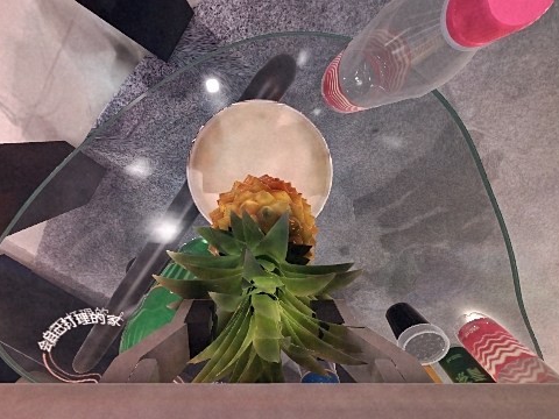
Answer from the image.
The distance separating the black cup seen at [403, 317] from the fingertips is 14 inches.
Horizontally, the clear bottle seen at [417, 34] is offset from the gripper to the right.
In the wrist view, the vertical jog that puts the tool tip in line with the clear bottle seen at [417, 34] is 5 inches up.
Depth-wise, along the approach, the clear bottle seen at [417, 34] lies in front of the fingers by 2 inches.
